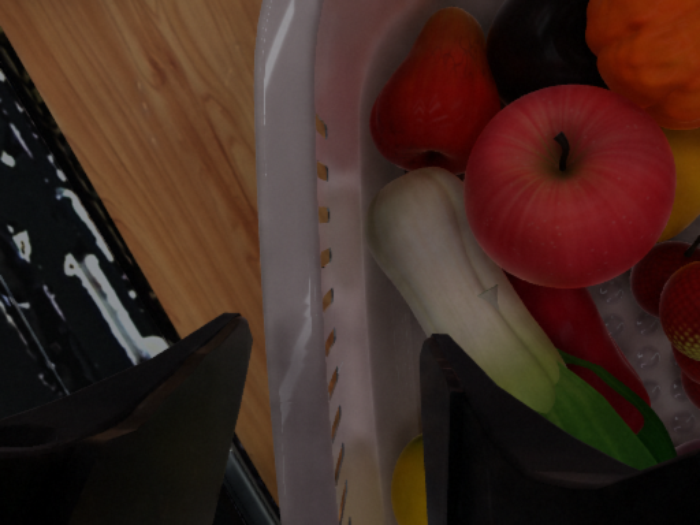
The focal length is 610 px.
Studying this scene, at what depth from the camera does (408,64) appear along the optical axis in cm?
26.7

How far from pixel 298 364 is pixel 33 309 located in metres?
0.213

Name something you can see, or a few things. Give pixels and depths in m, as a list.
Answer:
- red apple [611, 182]: 0.206 m

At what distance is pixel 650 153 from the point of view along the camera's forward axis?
208mm

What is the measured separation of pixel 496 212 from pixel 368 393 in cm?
9.5

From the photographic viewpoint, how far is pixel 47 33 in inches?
12.22

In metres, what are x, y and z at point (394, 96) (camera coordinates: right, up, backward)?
(0.019, 0.071, -0.261)

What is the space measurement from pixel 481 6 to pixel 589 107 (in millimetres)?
108

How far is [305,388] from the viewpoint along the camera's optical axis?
0.568 ft

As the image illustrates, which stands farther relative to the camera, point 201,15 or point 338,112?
point 201,15

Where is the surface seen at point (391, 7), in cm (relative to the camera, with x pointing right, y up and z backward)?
(1.7, 10.3, -24.7)

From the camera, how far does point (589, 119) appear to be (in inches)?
8.50

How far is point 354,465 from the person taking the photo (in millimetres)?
224

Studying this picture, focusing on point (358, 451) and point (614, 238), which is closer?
point (614, 238)

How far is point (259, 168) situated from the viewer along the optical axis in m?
0.169

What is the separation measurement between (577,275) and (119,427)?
18.2cm

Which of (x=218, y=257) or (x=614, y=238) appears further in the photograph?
(x=218, y=257)

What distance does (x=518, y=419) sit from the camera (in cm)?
9.2
